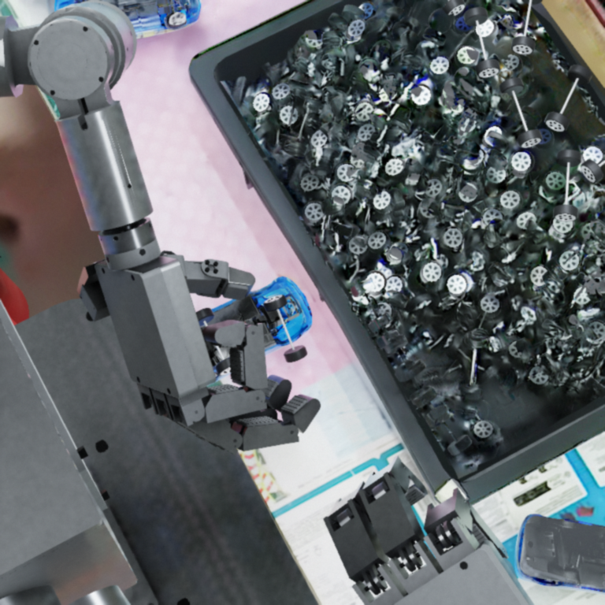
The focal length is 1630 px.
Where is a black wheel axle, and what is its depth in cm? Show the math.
Position in the image: (272, 304)
Endpoints: (272, 297), (297, 359)
Span in the image = sqrt((297 - 272)**2 + (359 - 297)**2) = 67 px
Real span ~ 5.8 cm
Distance = focal length * real span / span in the image = 1630 * 5.8 / 67 = 141.1 cm
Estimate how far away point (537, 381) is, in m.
1.382
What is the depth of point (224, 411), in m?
1.263
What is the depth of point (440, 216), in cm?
137.3
